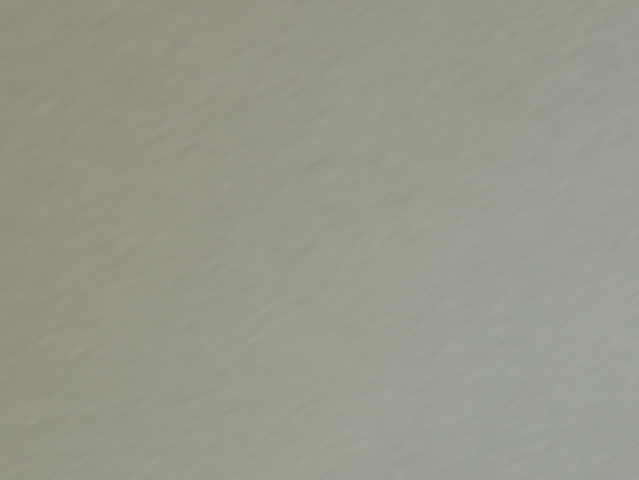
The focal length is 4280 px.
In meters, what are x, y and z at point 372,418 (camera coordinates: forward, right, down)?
(1.329, 0.016, 0.055)

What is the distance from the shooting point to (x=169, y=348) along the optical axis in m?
1.18

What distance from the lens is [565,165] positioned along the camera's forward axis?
1226 mm

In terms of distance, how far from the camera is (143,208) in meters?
1.08

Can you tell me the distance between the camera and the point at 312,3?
1031mm

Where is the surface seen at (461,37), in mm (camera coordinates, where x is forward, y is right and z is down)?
(1101, 37, -52)

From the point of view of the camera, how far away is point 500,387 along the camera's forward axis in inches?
54.02

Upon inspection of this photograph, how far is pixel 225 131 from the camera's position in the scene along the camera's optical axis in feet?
3.51

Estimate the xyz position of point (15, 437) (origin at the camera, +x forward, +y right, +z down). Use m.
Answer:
(1.174, -0.083, 0.054)

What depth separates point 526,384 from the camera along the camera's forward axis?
1385mm

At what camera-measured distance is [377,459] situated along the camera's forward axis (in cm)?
136.7

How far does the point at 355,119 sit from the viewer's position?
1.11 metres
